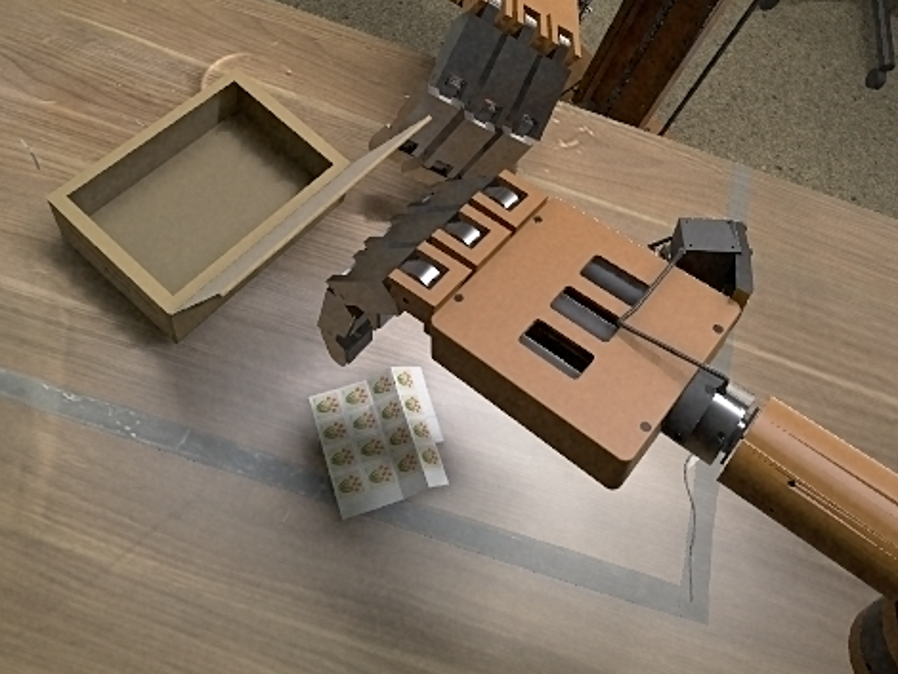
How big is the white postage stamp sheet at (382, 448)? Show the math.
True size ~ 10.0 cm
Edges: (361, 382), (399, 500)
Apparent size = sqrt((399 - 361)**2 + (500 - 382)**2) = 124 px
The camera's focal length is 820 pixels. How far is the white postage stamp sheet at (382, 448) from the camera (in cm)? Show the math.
Depth = focal length * true size / apparent size = 820 * 10.0 / 124 = 66.1 cm
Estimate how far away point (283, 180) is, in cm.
76.8
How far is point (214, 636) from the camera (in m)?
0.578
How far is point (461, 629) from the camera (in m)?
0.611
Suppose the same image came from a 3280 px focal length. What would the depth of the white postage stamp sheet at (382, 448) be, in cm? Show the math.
Depth = focal length * true size / apparent size = 3280 * 10.0 / 124 = 264.5 cm
